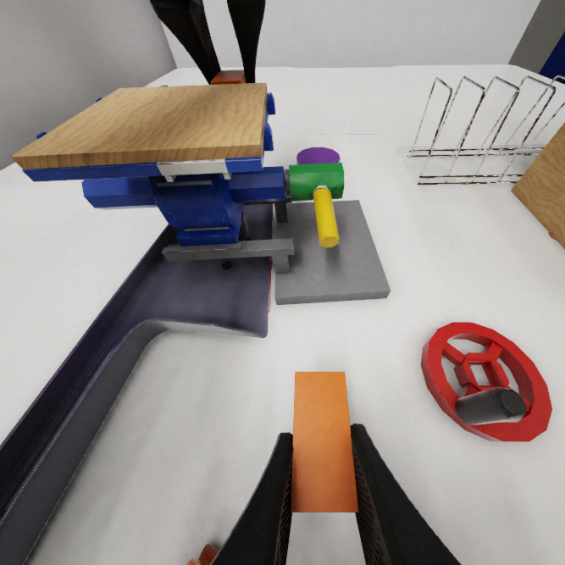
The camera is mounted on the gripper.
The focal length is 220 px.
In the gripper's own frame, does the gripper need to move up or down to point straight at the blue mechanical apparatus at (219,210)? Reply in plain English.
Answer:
For pointing at the blue mechanical apparatus at (219,210), the required vertical shift in the end effector's frame is up.
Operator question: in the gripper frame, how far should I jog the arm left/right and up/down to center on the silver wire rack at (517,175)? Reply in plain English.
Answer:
The alignment correction needed for the silver wire rack at (517,175) in the gripper's own frame is 27.8 centimetres right and 18.3 centimetres up.
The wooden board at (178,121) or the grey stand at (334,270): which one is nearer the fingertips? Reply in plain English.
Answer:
closer: the grey stand
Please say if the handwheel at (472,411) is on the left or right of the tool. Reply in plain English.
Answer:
My answer: right.
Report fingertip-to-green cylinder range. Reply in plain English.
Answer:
Approximately 15.9 centimetres.
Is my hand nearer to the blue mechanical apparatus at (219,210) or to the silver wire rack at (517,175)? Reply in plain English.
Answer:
The blue mechanical apparatus — that one's closer.
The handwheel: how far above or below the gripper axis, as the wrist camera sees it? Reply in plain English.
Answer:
0.2 centimetres up in the wrist view.
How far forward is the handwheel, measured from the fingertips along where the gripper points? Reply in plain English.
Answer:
It's 2.2 centimetres.
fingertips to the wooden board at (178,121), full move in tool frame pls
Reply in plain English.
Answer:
It's 7.7 centimetres left, 15.9 centimetres up and 4.1 centimetres forward in the gripper's frame.
